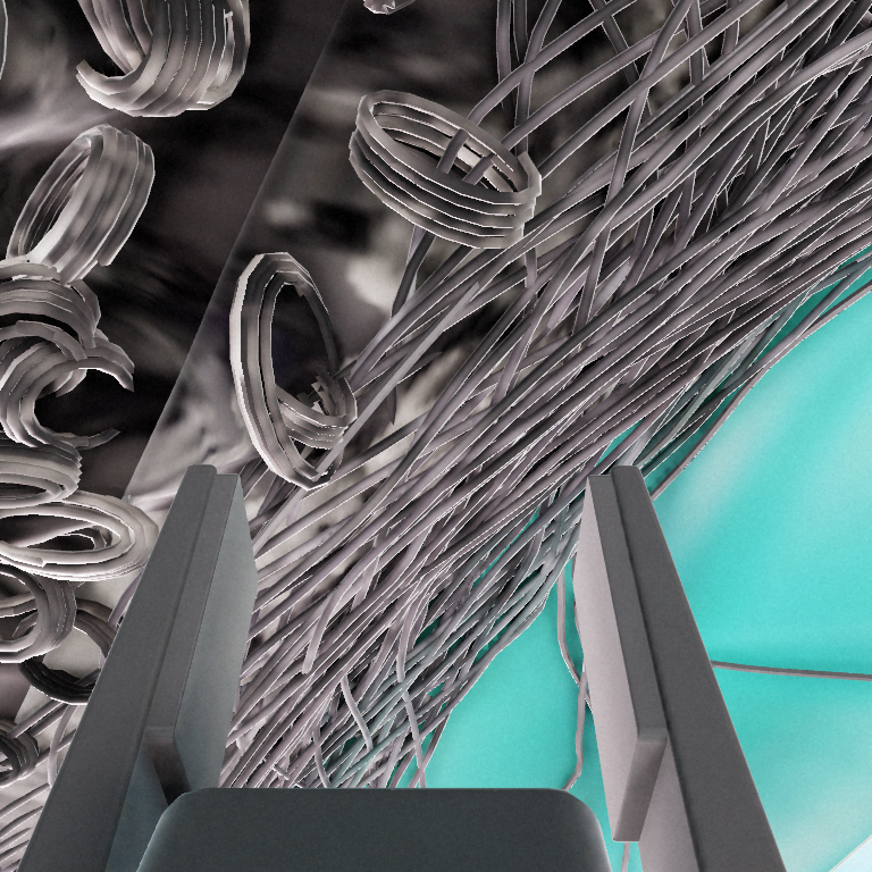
| closest to end effector among the spot at (40,401) and the spot at (317,706) | The spot at (40,401). |
| lateral move to align with the spot at (25,457) | Left: 105mm. |
| forward gap from the jaw tips along the approach axis to the spot at (25,457) | 90mm. |
